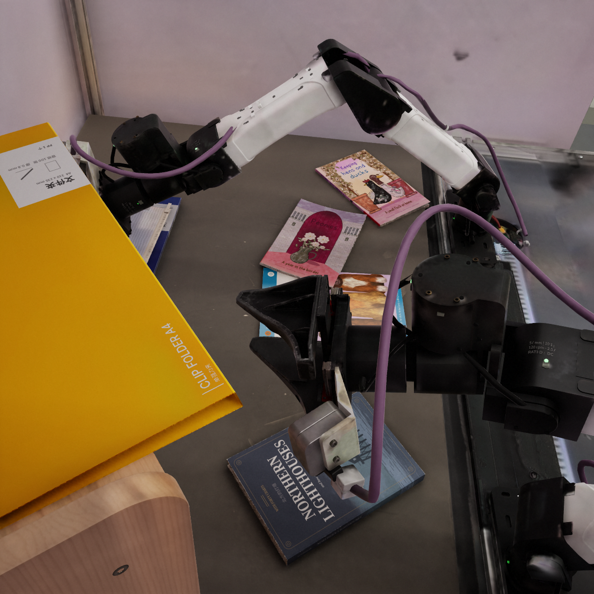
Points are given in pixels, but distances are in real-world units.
### Can you measure the spot at (x=390, y=129) to the spot at (x=64, y=99)? Reply in plain English.
The distance is about 722 mm.

### Can you measure the spot at (x=79, y=169) to the spot at (x=240, y=148)? Reply in plain English.
The distance is about 427 mm.

### Can you measure the spot at (x=390, y=143) to the spot at (x=89, y=7)? Reply in plain English.
The distance is about 677 mm.

